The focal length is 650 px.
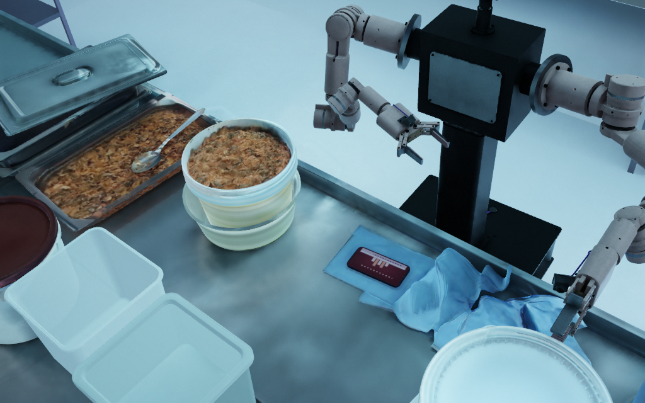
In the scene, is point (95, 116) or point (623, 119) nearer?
point (623, 119)

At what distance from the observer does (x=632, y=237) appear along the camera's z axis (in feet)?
3.899

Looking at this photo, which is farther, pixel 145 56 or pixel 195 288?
pixel 145 56

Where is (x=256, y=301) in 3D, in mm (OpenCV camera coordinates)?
(-156, 237, 1551)

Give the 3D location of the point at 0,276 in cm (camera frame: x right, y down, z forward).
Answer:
(-68.0, 15.8, 137.8)

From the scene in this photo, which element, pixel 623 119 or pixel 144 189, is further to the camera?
pixel 144 189

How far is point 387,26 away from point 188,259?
2.943 ft

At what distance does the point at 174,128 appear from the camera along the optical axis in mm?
1999

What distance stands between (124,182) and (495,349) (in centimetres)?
118.1

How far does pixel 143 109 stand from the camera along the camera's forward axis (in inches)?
81.14

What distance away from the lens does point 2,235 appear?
4.805ft

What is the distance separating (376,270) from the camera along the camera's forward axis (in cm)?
158.2

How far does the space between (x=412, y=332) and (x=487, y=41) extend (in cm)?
82.3

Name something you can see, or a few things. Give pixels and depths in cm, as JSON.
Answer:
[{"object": "crumpled blue paper towel", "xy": [422, 299], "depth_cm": 149.4}, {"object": "flat blue paper sheet", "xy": [371, 240], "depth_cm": 166.2}, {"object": "steel pan cover", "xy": [26, 91], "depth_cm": 202.4}, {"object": "low yogurt tub", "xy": [255, 235], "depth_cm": 162.0}, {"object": "phone", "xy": [377, 266], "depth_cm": 159.0}]

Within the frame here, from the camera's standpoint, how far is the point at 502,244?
7.884ft

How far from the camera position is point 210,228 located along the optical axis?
1614 millimetres

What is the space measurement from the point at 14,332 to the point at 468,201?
1384mm

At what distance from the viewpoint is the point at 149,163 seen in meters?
1.883
